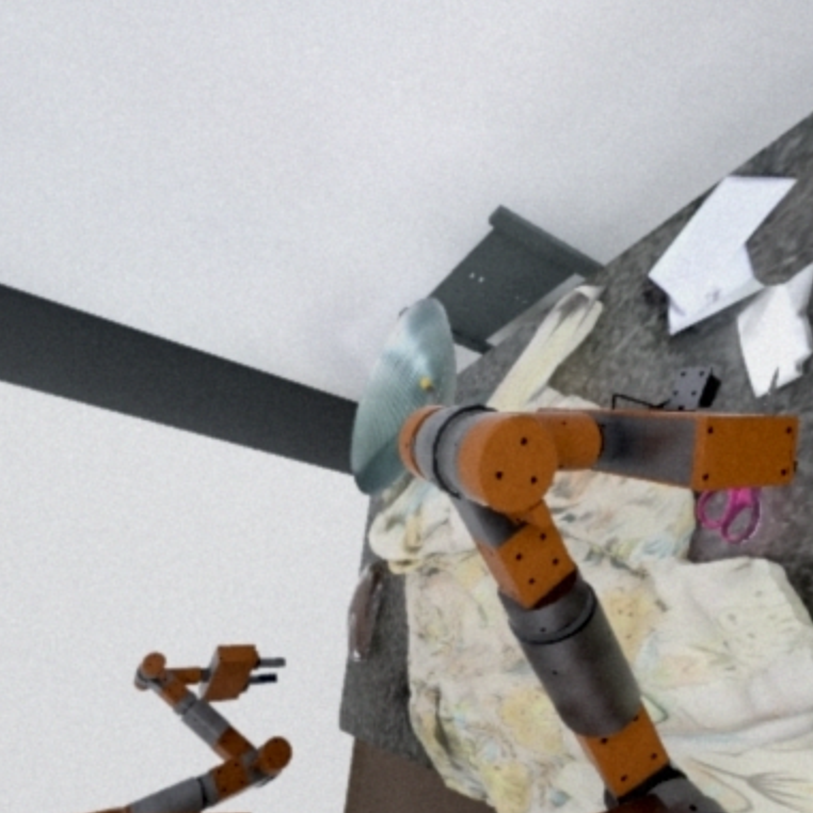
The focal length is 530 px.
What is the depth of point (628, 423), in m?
0.348
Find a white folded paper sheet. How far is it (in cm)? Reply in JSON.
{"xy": [732, 278], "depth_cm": 63.7}
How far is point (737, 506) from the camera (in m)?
0.437
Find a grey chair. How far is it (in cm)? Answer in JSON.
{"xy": [525, 250], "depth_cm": 101.4}
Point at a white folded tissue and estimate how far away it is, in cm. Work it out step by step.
Position in the image: (771, 344)
Endpoints: (738, 326), (810, 329)
Size in pixels = sqrt((810 - 738)^2 + (329 - 326)^2) = 72 px
Real size ≈ 7.6 cm
Depth = focal length * real size / size in pixels = 530 * 7.6 / 72 = 55.9 cm
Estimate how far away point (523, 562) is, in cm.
28.8
